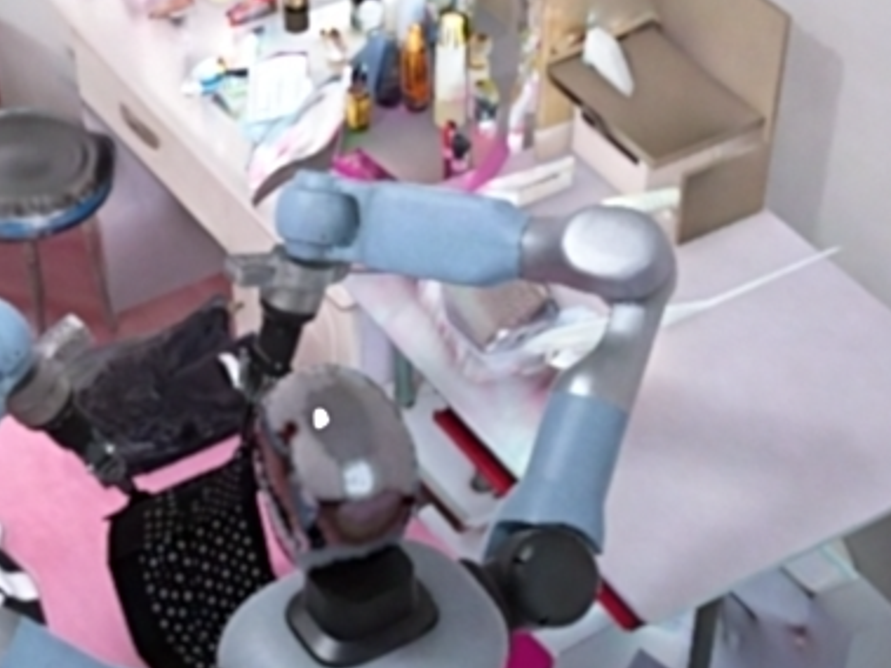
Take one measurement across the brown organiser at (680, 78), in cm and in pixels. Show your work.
Real size ≈ 32.5 cm
Edges: (538, 66), (780, 101)
Apparent size = √((780 - 538)² + (101 - 66)²) = 245 px
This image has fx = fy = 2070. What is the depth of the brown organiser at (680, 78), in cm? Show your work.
Depth = focal length · real size / apparent size = 2070 · 32.5 / 245 = 274.6 cm
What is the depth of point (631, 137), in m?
2.656
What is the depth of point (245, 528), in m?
2.573
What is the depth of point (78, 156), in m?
3.531
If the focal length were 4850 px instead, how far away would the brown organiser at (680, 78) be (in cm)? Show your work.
Depth = focal length · real size / apparent size = 4850 · 32.5 / 245 = 643.4 cm
